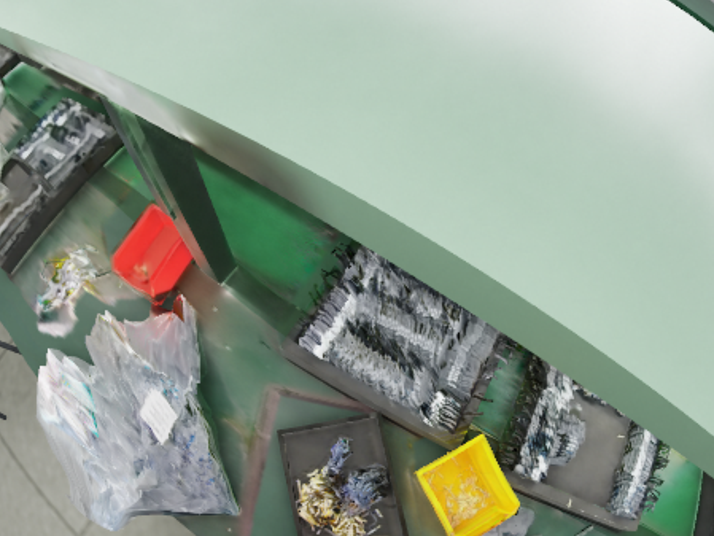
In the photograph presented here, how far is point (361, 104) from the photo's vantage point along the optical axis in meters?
0.226

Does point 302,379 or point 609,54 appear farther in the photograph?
point 302,379

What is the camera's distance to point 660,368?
0.161 meters

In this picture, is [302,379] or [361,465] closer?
[361,465]

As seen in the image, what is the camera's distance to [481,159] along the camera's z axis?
0.693 feet

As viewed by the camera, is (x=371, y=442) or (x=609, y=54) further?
(x=371, y=442)

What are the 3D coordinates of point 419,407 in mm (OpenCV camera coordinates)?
(87, 195, 541)

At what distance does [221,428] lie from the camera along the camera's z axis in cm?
55.4

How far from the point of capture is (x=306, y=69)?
0.240 meters

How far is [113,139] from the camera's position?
0.759 meters

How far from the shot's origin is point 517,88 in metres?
0.247

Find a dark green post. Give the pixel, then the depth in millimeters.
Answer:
(161, 174), 394 millimeters

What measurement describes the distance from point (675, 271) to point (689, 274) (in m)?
0.014

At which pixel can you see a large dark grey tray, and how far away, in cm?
[352,390], 54.1 cm

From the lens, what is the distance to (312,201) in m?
0.223

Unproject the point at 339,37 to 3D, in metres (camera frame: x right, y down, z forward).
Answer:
(-0.012, -0.166, 0.260)

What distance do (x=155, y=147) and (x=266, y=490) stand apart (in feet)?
1.558

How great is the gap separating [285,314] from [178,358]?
0.185 m

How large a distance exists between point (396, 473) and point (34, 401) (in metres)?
1.492
